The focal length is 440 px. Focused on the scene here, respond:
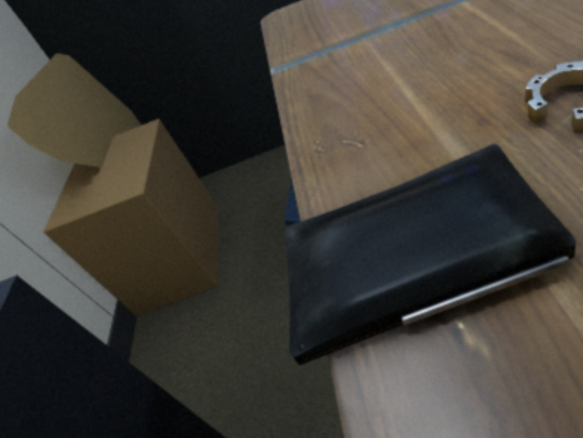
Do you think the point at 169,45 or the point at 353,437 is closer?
the point at 353,437

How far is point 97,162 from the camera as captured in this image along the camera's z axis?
1489 millimetres

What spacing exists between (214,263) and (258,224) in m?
0.233

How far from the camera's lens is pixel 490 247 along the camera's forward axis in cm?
19.1

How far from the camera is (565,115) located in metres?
0.264

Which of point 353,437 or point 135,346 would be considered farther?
point 135,346

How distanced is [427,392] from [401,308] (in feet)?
0.123

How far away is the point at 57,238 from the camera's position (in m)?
1.352

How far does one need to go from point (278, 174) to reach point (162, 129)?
20.46 inches

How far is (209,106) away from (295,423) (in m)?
1.340

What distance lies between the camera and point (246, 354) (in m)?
1.318

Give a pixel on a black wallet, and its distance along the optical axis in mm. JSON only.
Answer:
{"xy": [405, 256], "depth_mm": 206}

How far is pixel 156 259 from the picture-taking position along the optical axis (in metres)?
1.450

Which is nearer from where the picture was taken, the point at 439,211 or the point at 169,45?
the point at 439,211

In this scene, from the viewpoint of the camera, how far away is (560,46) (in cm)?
32.0

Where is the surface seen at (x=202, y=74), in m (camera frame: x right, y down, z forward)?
(-0.347, -0.590, 1.838)

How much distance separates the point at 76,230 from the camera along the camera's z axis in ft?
4.408

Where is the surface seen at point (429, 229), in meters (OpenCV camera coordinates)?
(0.071, 0.005, 0.212)
